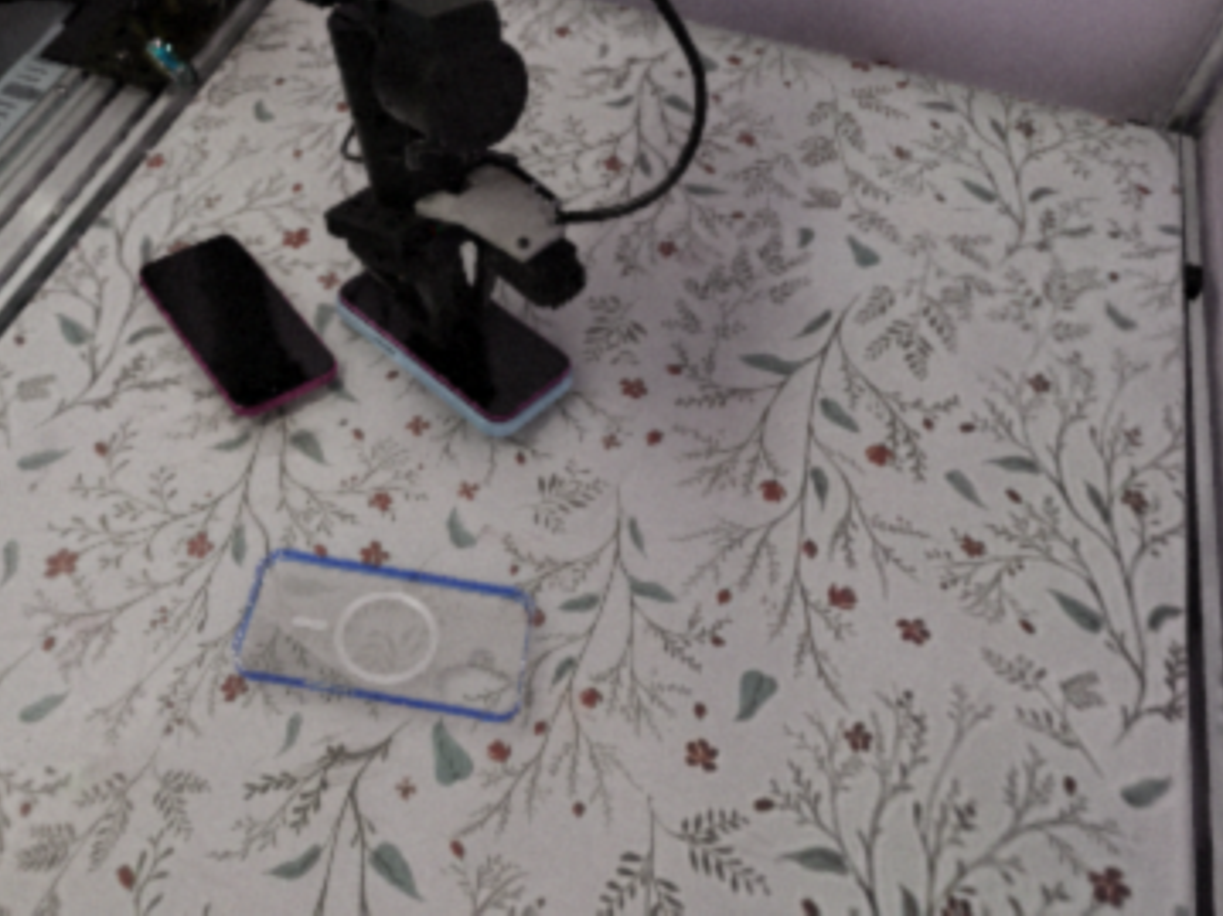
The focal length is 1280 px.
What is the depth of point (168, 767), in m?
0.62
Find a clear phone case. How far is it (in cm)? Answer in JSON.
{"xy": [345, 624], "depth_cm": 67.0}
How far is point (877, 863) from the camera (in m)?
0.60
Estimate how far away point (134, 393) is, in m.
0.77
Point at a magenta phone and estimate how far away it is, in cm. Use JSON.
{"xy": [202, 280], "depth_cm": 81.9}
